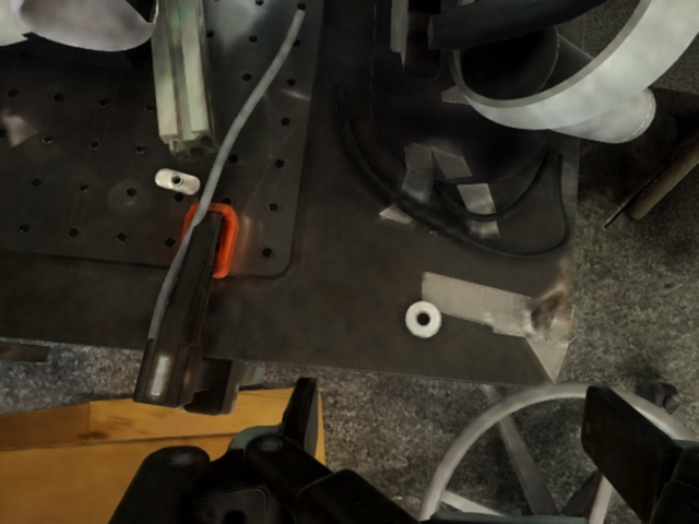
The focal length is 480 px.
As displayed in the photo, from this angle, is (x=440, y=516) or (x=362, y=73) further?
(x=362, y=73)

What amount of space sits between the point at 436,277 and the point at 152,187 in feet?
0.531

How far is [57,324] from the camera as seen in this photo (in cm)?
25.3

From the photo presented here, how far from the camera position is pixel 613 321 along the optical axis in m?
1.036

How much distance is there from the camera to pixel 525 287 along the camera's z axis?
266mm

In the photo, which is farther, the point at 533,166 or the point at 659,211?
the point at 659,211

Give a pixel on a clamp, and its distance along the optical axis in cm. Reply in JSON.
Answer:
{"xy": [186, 386], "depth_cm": 21.2}

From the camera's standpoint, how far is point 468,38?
17.7 centimetres

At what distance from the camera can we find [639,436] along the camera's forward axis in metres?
0.124

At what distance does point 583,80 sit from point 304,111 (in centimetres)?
15.4

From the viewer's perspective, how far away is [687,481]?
99 mm

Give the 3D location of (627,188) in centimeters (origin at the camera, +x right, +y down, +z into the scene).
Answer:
(63.9, -17.0, 110.5)

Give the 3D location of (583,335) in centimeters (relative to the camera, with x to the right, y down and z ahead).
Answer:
(50.0, 15.7, 102.6)

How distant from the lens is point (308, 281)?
0.863ft

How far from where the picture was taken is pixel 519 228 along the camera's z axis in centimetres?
27.4

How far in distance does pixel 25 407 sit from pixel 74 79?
2.969ft

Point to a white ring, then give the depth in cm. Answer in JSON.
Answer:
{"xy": [433, 313], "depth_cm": 25.8}

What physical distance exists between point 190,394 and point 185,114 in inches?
5.58

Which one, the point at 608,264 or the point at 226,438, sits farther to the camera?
the point at 608,264
